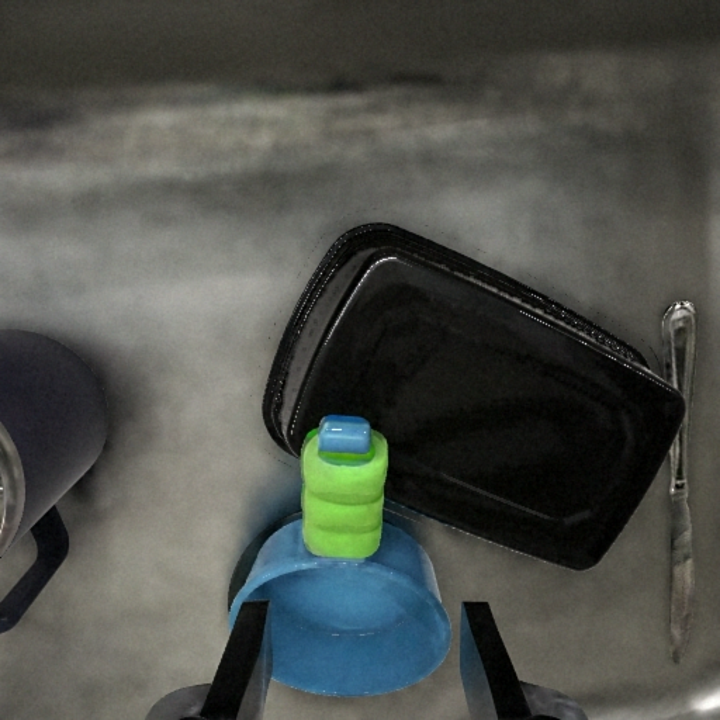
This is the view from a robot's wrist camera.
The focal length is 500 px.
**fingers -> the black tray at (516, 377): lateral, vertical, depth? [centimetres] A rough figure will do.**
Right: 7 cm, up: 5 cm and forward: 11 cm

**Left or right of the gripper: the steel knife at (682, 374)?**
Right

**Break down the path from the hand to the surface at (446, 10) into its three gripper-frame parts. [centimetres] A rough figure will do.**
Right: 3 cm, up: 19 cm and forward: 8 cm

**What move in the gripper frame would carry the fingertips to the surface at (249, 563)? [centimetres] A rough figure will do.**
Left: 7 cm, down: 7 cm and forward: 15 cm

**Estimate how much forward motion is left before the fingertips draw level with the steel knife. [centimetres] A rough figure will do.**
16 cm

